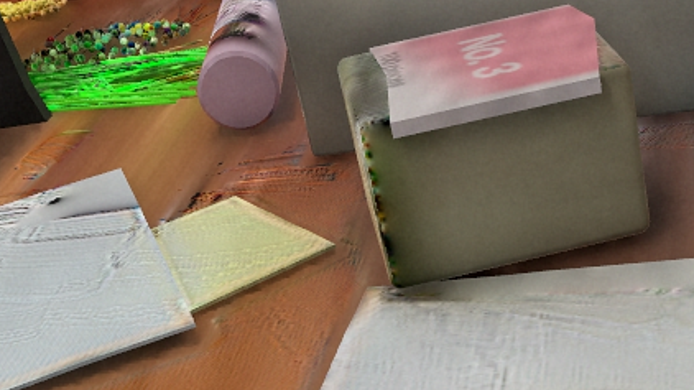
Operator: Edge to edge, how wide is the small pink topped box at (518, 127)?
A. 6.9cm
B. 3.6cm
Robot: A
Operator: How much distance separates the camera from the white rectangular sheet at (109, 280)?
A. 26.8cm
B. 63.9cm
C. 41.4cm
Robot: C
